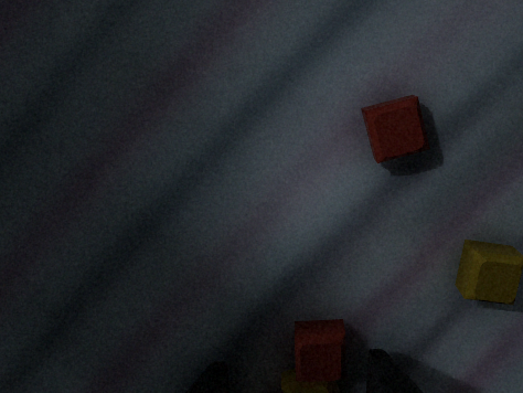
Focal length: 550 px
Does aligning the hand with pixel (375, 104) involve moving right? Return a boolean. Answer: True
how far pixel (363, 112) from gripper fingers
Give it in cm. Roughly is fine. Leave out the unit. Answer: 6
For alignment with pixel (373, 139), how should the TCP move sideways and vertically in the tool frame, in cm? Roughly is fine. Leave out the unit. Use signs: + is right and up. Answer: 1, 5
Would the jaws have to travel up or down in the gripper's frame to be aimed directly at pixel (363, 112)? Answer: up
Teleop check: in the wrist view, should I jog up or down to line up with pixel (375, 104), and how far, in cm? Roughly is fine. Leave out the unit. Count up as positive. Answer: 5
